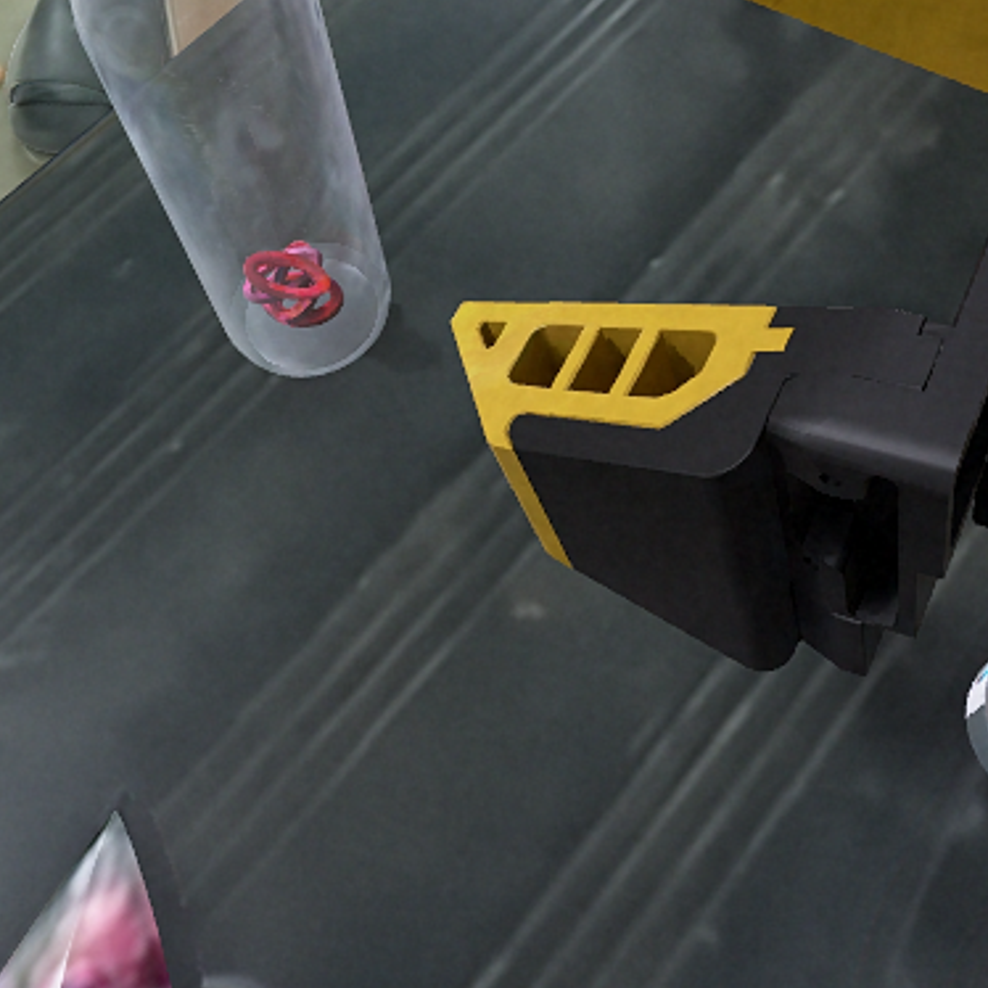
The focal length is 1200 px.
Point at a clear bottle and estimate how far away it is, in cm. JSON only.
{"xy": [202, 11], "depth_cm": 20.6}
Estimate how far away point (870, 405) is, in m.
0.13
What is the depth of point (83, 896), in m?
0.24
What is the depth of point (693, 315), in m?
0.15
